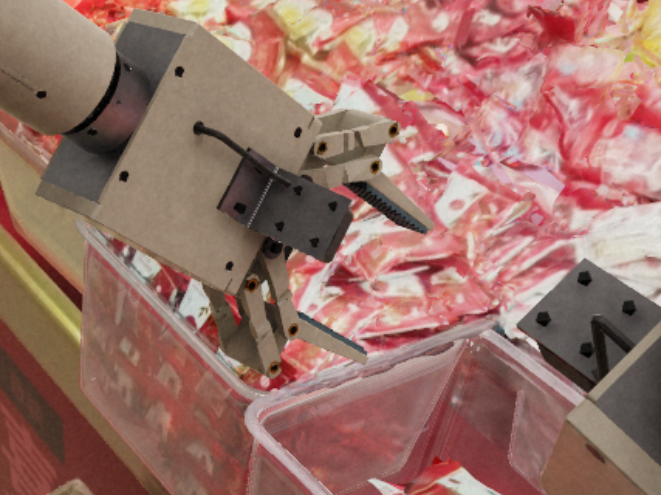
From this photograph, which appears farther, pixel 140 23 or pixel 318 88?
pixel 318 88

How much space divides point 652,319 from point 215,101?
0.671 ft

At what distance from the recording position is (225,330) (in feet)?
1.731

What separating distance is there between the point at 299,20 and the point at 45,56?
51.5 cm

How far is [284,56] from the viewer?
0.858m

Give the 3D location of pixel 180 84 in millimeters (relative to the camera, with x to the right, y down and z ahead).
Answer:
(-55, -59, 433)

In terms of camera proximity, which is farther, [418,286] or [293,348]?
[418,286]

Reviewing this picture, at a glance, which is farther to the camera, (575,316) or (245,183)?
(245,183)

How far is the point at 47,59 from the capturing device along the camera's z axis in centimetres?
39.1

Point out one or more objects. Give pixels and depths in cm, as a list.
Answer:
- clear display bin [183,395]: 67.9 cm
- white candy packet [637,228]: 74.9 cm

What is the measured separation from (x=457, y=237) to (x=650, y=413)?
1.538ft

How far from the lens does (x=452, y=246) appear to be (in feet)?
2.262

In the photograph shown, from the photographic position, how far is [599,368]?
28.1 centimetres

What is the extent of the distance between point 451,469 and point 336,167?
0.942 feet

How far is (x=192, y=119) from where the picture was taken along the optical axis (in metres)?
0.442

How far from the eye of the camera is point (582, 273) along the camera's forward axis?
31.8 centimetres

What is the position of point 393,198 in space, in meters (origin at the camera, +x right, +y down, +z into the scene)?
(0.029, -0.023, 0.548)

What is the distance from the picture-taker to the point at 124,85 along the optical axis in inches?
16.53
